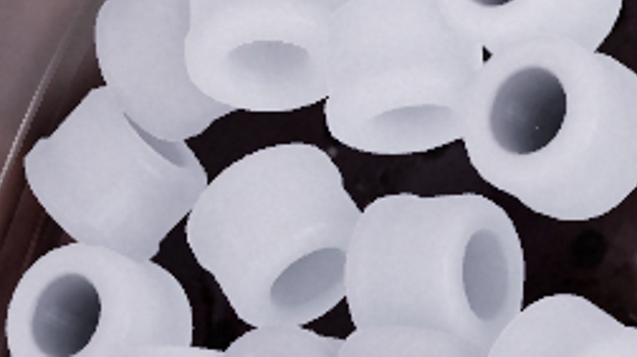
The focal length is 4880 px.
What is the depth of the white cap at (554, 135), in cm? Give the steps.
Real size ≈ 2.5 cm
Edges: (526, 205), (589, 51)
Apparent size = sqrt((589 - 526)^2 + (205 - 51)^2) = 166 px
Depth = focal length * real size / apparent size = 4880 * 2.5 / 166 = 73.5 cm
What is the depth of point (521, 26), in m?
0.683
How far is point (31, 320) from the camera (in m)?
0.715
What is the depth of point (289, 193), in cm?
69.4
